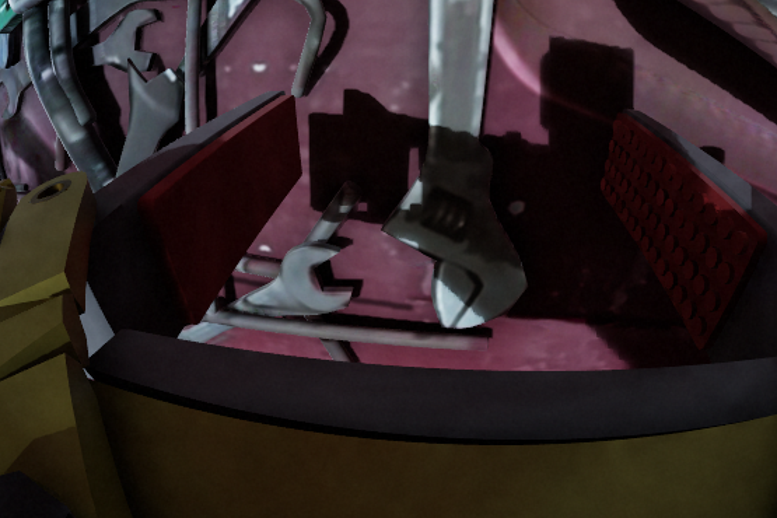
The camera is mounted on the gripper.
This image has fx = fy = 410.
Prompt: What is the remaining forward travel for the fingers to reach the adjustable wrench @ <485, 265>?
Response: about 16 mm

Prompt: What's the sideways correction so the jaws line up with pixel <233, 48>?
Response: left by 77 mm

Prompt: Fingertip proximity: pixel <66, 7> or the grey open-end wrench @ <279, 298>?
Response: the grey open-end wrench @ <279, 298>

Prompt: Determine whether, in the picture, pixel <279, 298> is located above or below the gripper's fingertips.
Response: below

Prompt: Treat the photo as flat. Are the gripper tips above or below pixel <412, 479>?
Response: above

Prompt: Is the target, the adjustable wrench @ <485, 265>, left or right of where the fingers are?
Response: right

